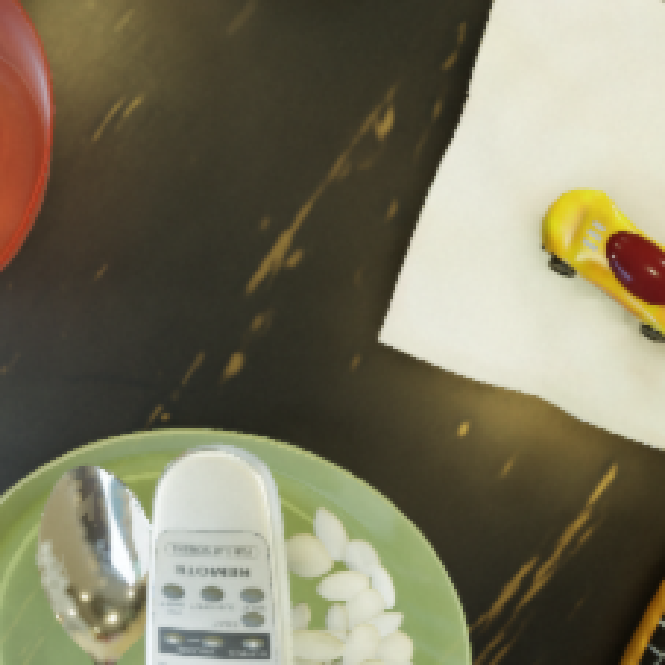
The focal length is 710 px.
- Report the depth value at the silver remote controller at (191, 613).
- 0.198 m
- The silver spoon at (80, 566) — depth?
- 0.220 m
- Find the distance between point (303, 36) and the camera.
- 0.228 m
- Give me the depth of the white napkin at (543, 74).
- 0.233 m
- Point (68, 546) closer than 0.3 m to the lens? Write 1 for yes and 0 for no.
- 1
- Guess how far point (65, 502) is from the lens.
- 0.211 m
